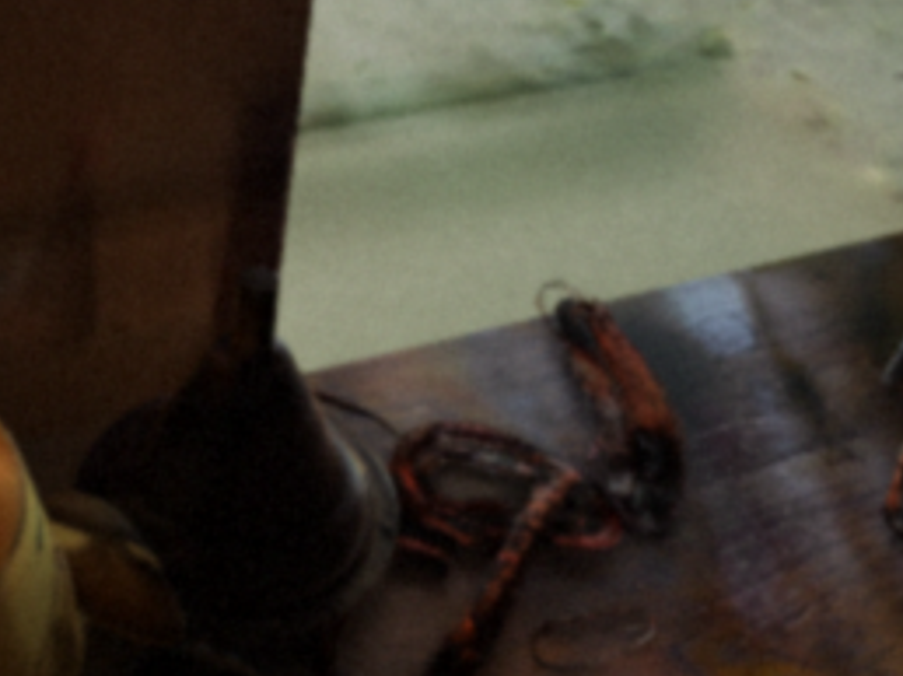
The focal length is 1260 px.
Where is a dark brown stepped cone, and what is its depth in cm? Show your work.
Location: (243, 544)
Opposite edges: (178, 386), (346, 612)
Size in pixels = √((346 - 178)² + (612 - 386)²) = 282 px
Real size ≈ 16.6 cm
Distance = focal length · real size / size in pixels = 1260 · 16.6 / 282 = 74.2 cm
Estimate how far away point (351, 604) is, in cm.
74.1
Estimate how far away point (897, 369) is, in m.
0.939
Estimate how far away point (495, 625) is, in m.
0.752
